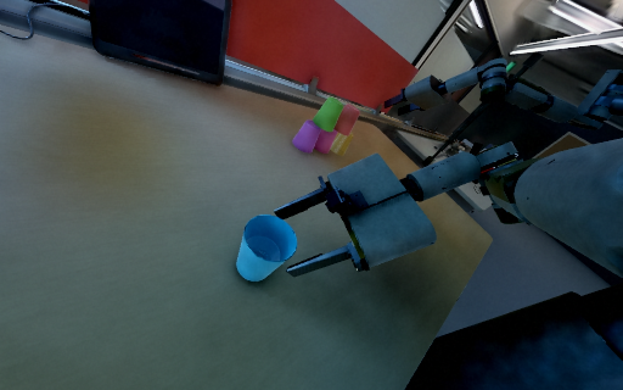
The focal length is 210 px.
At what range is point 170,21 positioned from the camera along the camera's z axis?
1.813 feet

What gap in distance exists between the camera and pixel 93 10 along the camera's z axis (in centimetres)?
47.0

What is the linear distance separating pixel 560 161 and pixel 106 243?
1.354 ft

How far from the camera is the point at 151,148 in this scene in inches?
15.57

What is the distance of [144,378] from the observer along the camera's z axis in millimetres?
202

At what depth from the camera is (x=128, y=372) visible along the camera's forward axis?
0.656ft

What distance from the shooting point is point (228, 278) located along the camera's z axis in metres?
0.30

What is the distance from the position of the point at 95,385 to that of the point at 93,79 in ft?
1.83

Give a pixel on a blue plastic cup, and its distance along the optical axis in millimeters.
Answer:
[269, 233], 327 millimeters

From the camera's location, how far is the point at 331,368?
285mm

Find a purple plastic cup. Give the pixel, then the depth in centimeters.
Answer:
(308,138), 64.8 centimeters

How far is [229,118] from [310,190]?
1.033 ft

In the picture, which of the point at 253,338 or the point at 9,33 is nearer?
the point at 253,338

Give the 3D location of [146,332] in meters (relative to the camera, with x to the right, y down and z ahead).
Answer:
(-0.176, 0.147, 0.224)

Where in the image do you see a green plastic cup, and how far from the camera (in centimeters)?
(327, 110), 62.4 centimeters

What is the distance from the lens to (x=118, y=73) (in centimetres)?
50.0

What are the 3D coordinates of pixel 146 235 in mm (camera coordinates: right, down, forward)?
(-227, 56, 289)

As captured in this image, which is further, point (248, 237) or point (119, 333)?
point (248, 237)

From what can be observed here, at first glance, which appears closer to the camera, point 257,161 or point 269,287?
point 269,287

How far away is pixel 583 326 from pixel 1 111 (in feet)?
3.02
